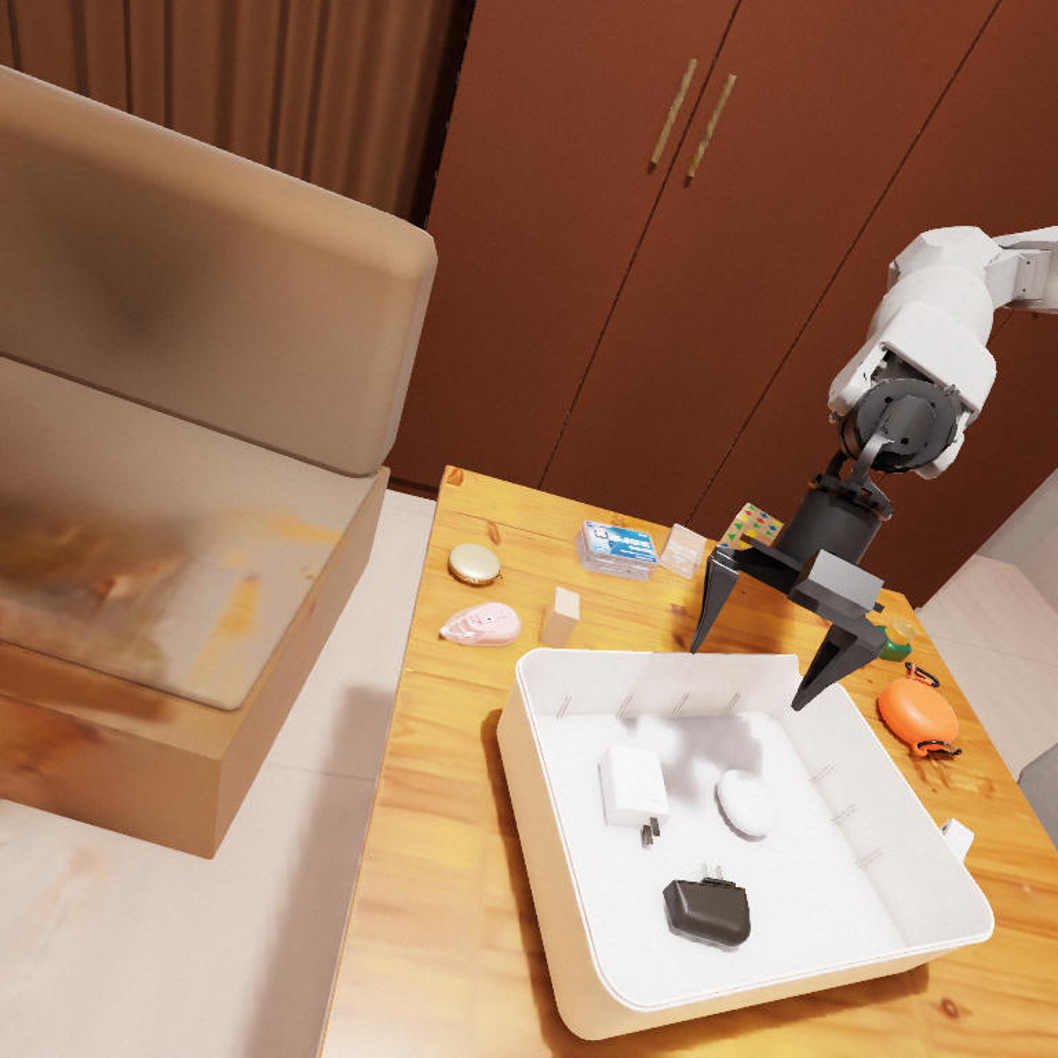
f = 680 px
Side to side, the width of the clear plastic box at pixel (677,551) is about 1.9 inches.
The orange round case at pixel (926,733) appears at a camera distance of 27.8 inches.
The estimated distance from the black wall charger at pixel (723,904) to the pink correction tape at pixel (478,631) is 11.6 inches.
